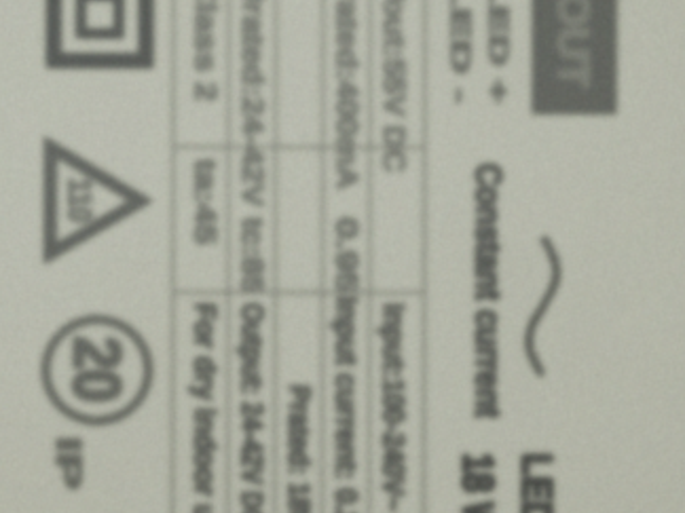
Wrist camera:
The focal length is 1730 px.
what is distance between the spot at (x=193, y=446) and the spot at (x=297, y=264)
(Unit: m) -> 0.011 m
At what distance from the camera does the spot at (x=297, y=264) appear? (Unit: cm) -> 8.8 cm
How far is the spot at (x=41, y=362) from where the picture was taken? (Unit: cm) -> 8.7 cm
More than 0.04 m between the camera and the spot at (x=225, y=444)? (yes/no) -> yes
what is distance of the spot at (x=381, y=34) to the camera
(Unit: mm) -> 88 mm
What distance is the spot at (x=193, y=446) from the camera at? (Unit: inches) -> 3.5 in
